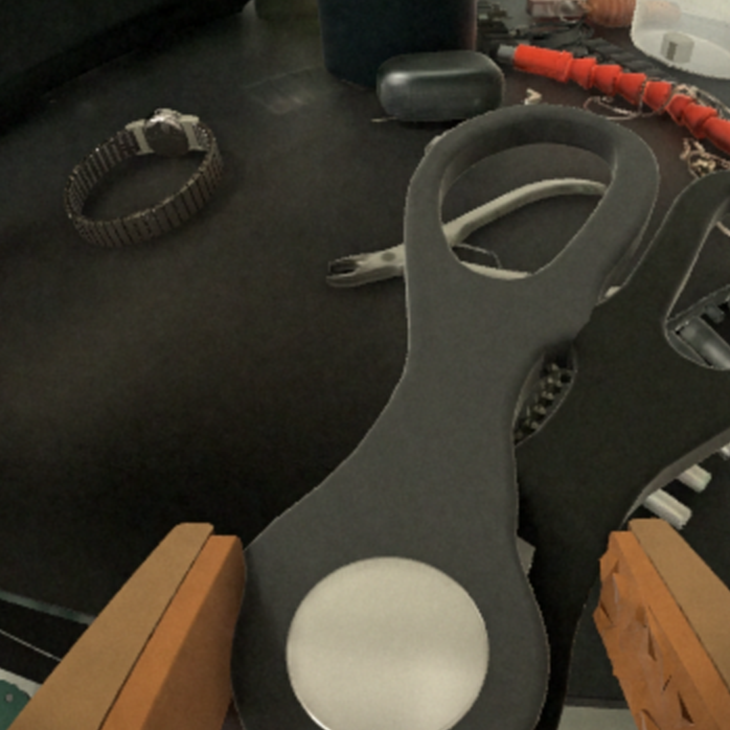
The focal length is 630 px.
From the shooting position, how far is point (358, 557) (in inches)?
2.36

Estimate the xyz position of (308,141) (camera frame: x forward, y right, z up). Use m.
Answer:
(0.277, -0.027, 0.102)

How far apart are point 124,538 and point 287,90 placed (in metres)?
0.244

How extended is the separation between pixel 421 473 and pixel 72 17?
394 millimetres

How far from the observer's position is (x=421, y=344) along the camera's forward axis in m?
0.079

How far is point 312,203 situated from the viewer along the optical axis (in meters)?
0.245

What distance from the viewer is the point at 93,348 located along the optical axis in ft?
0.686

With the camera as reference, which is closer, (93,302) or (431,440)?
(431,440)

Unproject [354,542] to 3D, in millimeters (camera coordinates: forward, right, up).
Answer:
(61, -1, -18)

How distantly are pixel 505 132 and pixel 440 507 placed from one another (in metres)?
0.090

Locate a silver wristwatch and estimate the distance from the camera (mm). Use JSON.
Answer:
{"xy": [124, 231], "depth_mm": 235}

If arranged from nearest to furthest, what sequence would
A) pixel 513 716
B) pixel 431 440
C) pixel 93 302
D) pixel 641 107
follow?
pixel 513 716 < pixel 431 440 < pixel 93 302 < pixel 641 107

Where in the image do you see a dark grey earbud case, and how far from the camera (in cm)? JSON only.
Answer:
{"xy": [457, 72], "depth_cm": 25.8}

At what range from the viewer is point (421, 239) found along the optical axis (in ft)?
0.311

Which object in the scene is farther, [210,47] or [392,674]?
[210,47]

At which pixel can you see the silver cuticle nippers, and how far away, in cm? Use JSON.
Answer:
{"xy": [496, 210], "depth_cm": 22.6}

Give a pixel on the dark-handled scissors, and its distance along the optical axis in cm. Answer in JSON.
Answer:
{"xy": [411, 649], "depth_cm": 5.3}

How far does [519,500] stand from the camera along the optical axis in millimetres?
67

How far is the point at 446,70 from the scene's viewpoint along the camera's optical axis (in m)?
0.259

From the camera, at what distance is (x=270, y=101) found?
30.7 centimetres

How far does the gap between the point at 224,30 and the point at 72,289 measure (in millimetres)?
253
